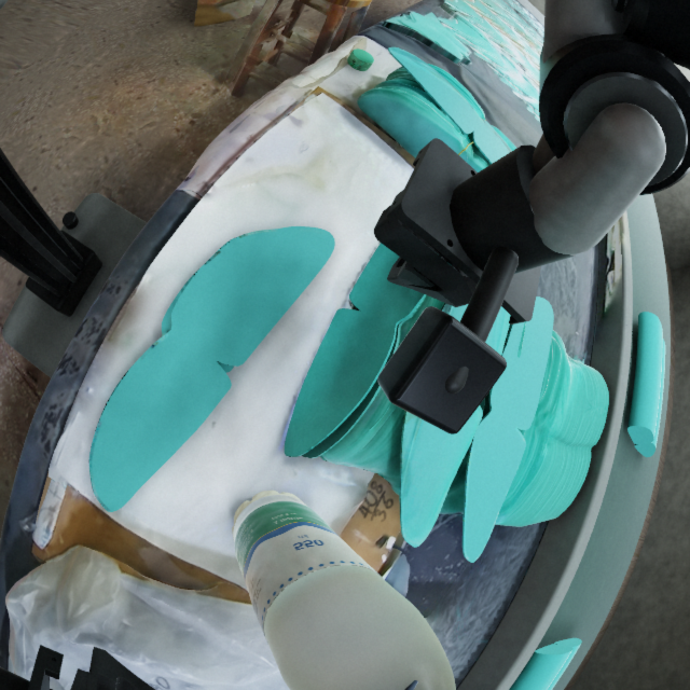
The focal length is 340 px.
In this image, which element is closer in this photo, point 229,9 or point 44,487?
point 44,487

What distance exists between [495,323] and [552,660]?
666 mm

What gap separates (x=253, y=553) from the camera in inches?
5.95

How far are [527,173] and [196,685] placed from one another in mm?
430

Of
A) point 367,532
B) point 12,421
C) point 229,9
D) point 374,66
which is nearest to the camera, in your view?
point 367,532

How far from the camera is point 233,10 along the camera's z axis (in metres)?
0.980

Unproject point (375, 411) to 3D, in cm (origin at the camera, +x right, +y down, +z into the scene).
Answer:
(2.2, 4.8, 23.9)

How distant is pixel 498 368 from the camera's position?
0.133 metres

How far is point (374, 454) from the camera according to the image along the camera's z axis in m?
0.243

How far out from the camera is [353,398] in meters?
0.234

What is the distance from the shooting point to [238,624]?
0.180 m

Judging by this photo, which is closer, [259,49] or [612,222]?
[612,222]

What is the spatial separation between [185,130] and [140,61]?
0.515 meters

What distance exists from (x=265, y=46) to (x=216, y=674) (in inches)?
76.48

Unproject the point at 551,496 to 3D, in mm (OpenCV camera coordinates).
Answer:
(257, 188, 335)

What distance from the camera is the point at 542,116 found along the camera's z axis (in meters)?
0.076

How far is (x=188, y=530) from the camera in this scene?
207mm
